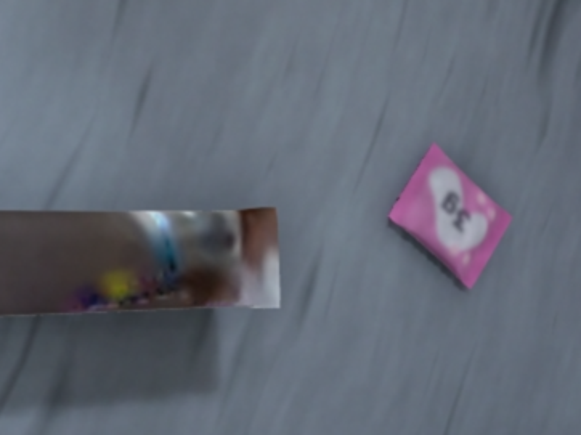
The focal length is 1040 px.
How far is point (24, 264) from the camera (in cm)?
19.9
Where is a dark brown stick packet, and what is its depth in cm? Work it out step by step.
Position in the image: (119, 257)
Opposite edges: (32, 210), (33, 314)
Span in the image = sqrt((33 - 32)^2 + (314 - 210)^2) = 104 px
True span: about 2.0 cm
Depth = focal length * true span / span in the image = 1040 * 2.0 / 104 = 20.0 cm
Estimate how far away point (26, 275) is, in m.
0.20
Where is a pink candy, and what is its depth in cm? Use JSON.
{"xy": [466, 222], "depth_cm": 29.2}
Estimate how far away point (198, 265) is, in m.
0.22
